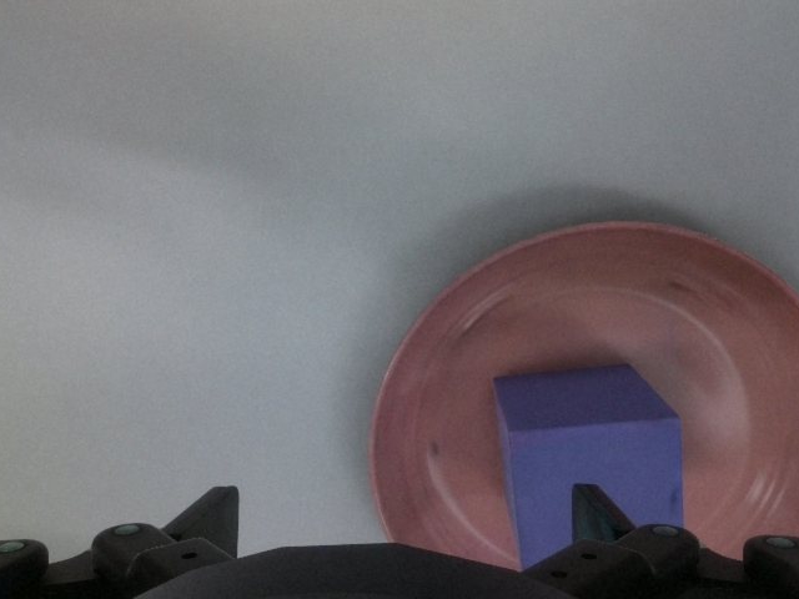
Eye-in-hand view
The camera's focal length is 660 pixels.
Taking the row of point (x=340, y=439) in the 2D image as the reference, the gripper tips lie below it.
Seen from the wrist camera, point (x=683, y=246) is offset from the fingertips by 10.7cm right.
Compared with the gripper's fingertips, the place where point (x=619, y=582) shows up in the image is lower.
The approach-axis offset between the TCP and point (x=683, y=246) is 7.6cm.
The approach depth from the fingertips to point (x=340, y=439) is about 12.2cm.
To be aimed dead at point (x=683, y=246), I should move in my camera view up.
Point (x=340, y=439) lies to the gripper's left.
